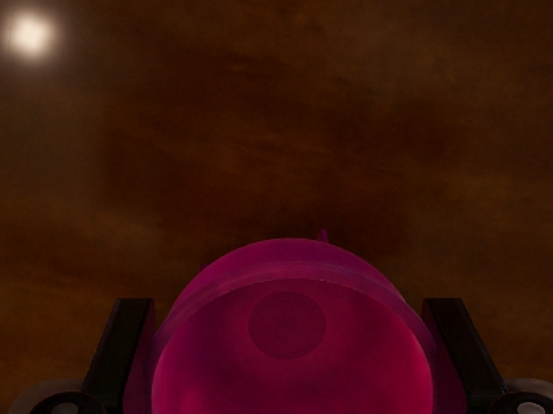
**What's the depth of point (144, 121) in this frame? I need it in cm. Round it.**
17 centimeters

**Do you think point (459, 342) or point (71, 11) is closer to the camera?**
Point (459, 342)

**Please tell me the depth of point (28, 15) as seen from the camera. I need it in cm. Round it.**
17 centimeters

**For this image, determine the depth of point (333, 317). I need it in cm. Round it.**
18 centimeters

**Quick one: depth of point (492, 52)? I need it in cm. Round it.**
17 centimeters

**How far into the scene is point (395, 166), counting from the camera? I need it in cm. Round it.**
18 centimeters

